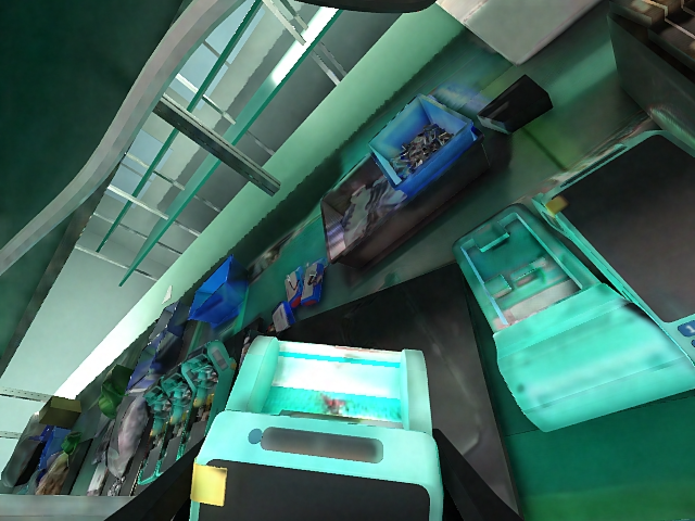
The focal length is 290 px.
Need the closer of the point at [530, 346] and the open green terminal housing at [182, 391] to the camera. the point at [530, 346]
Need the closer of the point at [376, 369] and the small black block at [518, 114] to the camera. the point at [376, 369]
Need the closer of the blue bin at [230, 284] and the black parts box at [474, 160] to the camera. the black parts box
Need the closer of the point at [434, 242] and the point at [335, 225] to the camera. the point at [434, 242]
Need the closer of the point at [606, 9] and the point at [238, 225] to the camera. the point at [606, 9]
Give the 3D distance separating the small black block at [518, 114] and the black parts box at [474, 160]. 7.3 cm
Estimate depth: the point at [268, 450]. 9.1 cm
